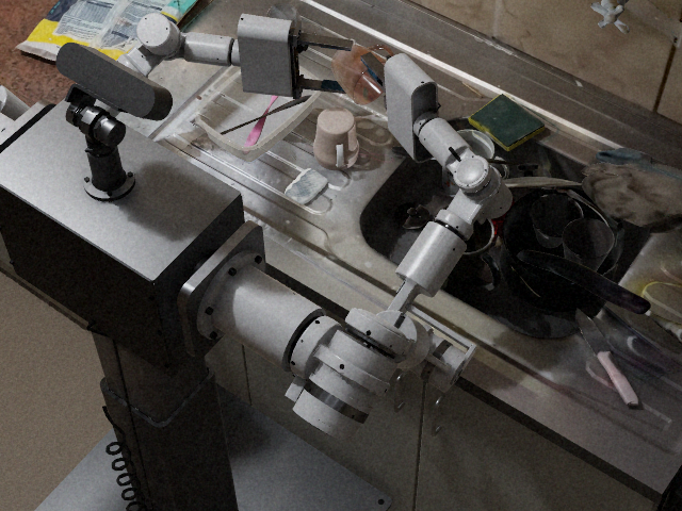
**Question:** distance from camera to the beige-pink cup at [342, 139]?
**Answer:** 2.25 m.

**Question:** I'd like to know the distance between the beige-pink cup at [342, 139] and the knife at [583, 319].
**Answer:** 0.52 m.

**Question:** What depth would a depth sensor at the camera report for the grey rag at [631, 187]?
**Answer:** 2.21 m.

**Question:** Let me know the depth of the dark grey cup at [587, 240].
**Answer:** 2.25 m.

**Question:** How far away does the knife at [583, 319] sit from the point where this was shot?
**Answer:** 2.11 m.

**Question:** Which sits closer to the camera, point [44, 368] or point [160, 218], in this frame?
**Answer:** Point [160, 218].

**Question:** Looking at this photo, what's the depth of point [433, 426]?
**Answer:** 2.22 m.

